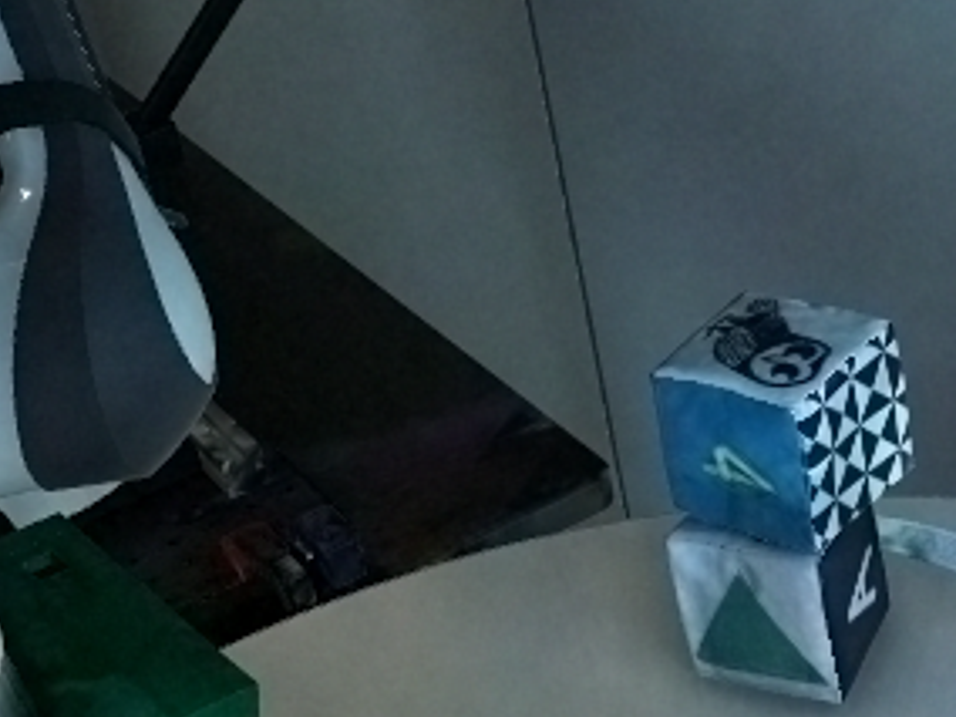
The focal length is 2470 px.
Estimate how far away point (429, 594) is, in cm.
123.7
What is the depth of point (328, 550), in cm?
132.1
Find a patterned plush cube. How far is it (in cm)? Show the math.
Position in the image: (759, 425)
Endpoints: (656, 398), (911, 445)
Apparent size = √((911 - 656)² + (445 - 398)²) = 259 px
Physical size ≈ 11.9 cm
Distance = focal length · physical size / apparent size = 2470 · 11.9 / 259 = 113.5 cm
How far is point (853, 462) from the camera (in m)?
1.08
